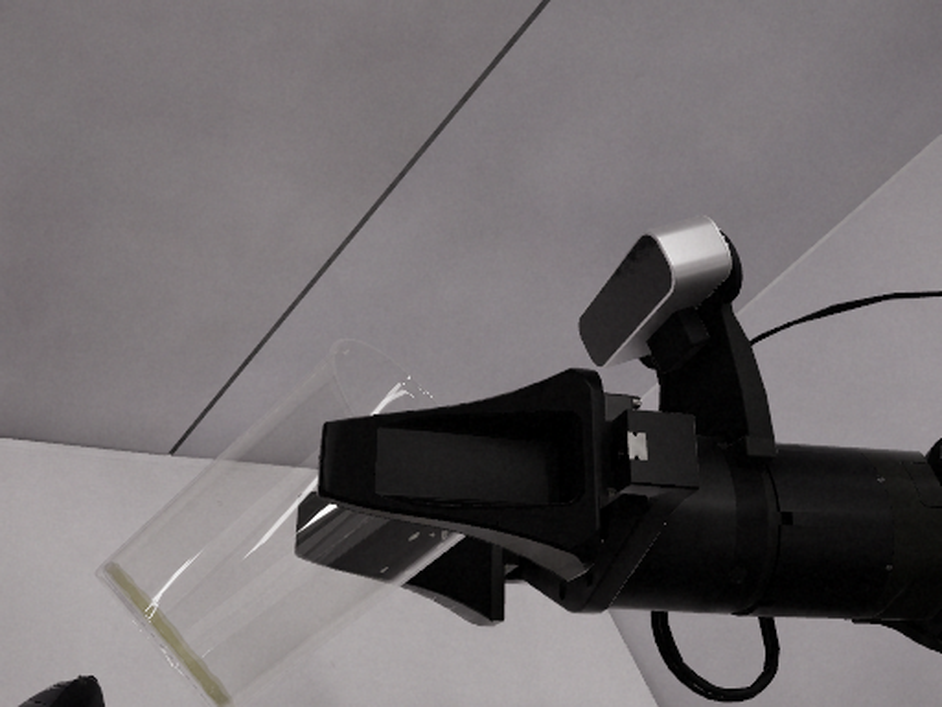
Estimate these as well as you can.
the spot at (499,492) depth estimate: 26.6 cm.
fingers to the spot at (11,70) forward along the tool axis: 33.0 cm.
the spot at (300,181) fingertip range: 44.6 cm.
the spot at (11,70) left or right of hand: Left.
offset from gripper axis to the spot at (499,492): 0.4 cm left; 3.1 cm down.
